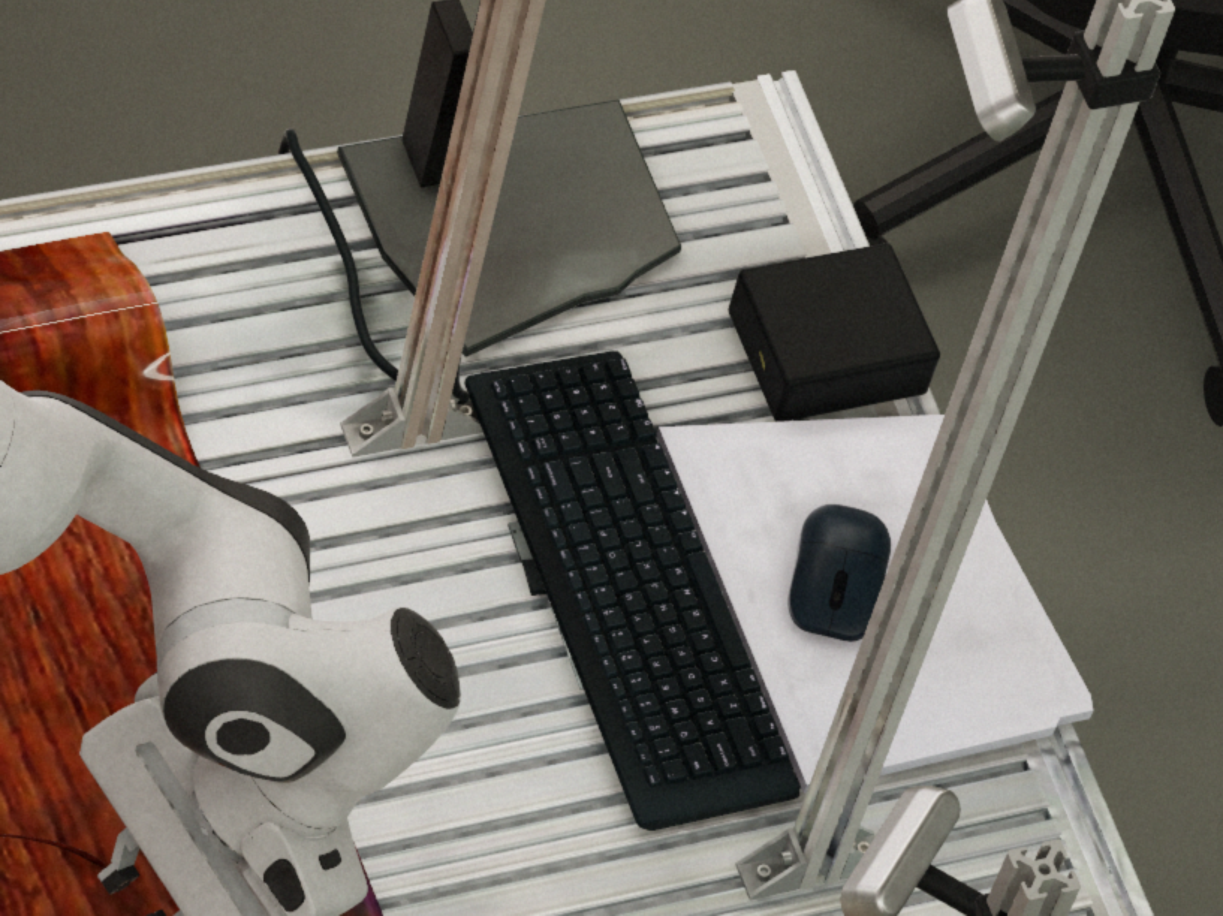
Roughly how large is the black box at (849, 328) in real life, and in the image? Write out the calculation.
Physical span ≈ 13.0 cm
Endpoints: (744, 349), (923, 314)
Span in pixels = √((923 − 744)² + (349 − 314)²) = 182 px
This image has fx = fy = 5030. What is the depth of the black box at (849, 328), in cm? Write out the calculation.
Distance = focal length × physical span / span in pixels = 5030 × 13.0 / 182 = 359.3 cm
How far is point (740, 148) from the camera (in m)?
3.711
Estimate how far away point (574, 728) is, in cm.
339.5
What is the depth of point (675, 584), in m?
3.450
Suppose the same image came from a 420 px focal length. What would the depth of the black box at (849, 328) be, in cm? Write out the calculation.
Distance = focal length × physical span / span in pixels = 420 × 13.0 / 182 = 30.0 cm
